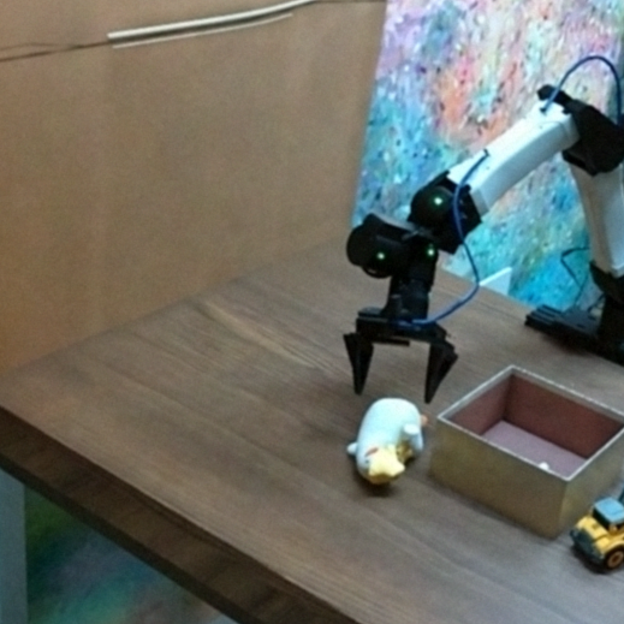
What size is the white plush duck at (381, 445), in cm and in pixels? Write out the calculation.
True size ≈ 11.2 cm
Edges: (359, 471), (415, 407)
Apparent size = √((415 - 359)² + (471 - 407)²) = 85 px
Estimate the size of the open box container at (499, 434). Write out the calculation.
True size ≈ 23.2 cm
Edges: (446, 410), (608, 486)
Apparent size = √((608 - 446)² + (486 - 410)²) = 179 px
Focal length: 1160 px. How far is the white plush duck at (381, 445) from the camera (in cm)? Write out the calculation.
Distance = focal length × true size / apparent size = 1160 × 11.2 / 85 = 152.8 cm
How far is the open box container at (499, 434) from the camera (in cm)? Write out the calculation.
Distance = focal length × true size / apparent size = 1160 × 23.2 / 179 = 150.3 cm
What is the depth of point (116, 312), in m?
1.692
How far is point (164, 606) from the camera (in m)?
2.101
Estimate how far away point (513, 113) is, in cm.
252.2
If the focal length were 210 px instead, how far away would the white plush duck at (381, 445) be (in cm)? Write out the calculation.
Distance = focal length × true size / apparent size = 210 × 11.2 / 85 = 27.7 cm
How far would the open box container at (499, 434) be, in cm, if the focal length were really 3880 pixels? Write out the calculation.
Distance = focal length × true size / apparent size = 3880 × 23.2 / 179 = 502.9 cm
